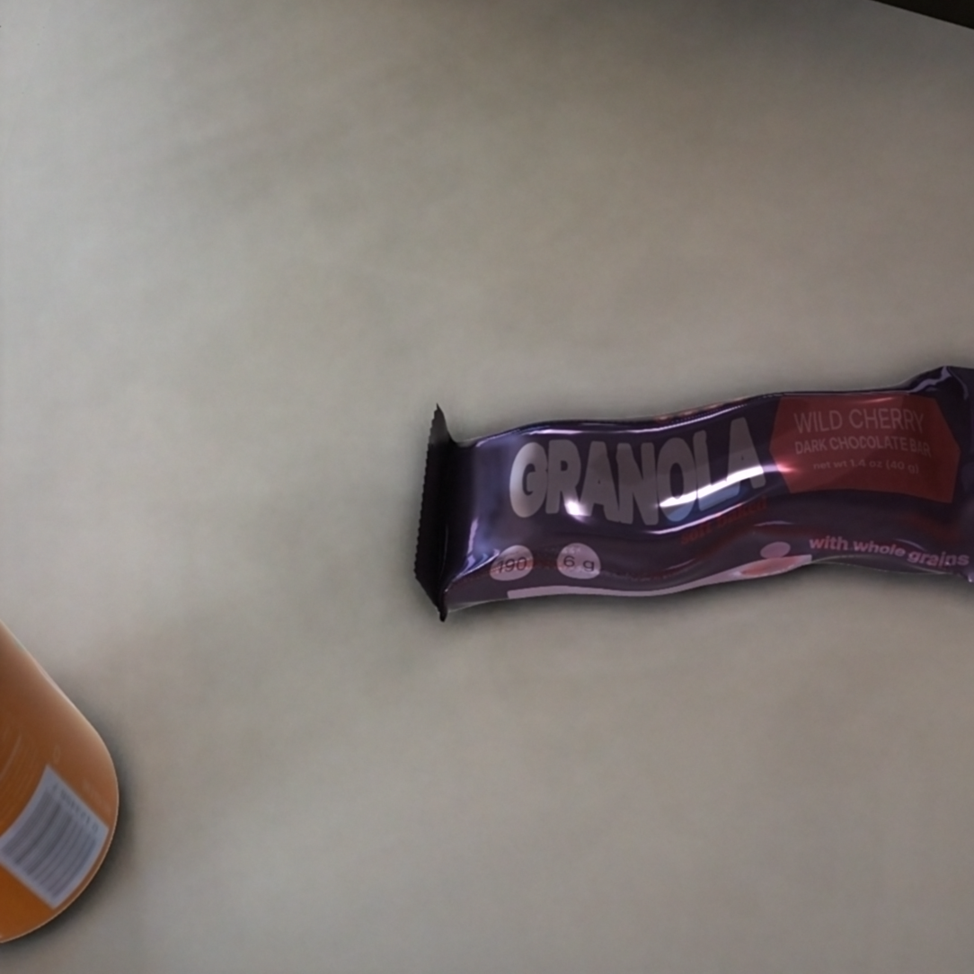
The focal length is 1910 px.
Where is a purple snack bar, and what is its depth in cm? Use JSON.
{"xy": [951, 495], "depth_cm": 42.5}
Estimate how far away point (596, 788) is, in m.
0.413
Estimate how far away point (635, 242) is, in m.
0.486
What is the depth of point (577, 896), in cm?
40.2
